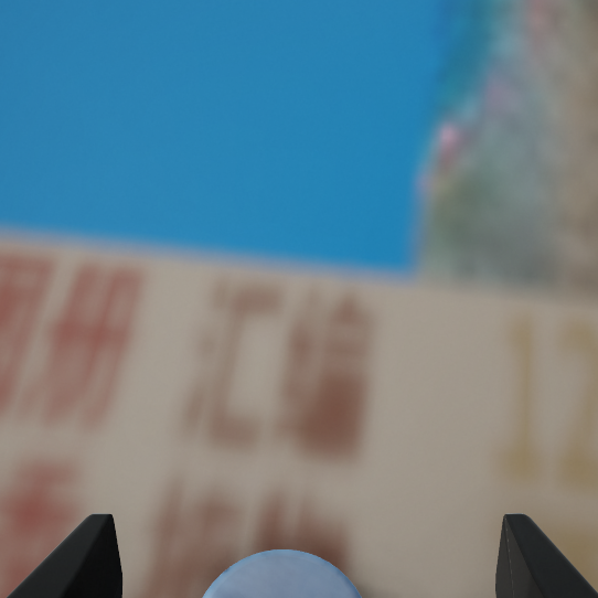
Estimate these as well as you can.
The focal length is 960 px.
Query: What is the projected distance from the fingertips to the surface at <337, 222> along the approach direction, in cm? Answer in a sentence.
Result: In the gripper's forward direction, the gap from the tips to the surface at <337, 222> measures 10 cm.
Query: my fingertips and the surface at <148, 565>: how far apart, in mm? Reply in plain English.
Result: Straight-line range from the fingertips to the surface at <148, 565>: 59 mm.
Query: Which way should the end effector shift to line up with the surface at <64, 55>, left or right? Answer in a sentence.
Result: Relative to the gripper, the surface at <64, 55> is on the left.
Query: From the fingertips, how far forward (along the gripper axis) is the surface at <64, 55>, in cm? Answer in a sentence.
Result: Ignoring sideways offset, the surface at <64, 55> is ahead of the fingertips along the gripper's pointing direction by 15 cm.
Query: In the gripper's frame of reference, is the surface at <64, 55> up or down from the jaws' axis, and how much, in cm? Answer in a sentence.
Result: In the gripper's frame, the vertical correction needed to align with the surface at <64, 55> is 2 cm up.
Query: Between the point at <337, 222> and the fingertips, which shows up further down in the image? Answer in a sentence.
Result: The fingertips are further down in the image.
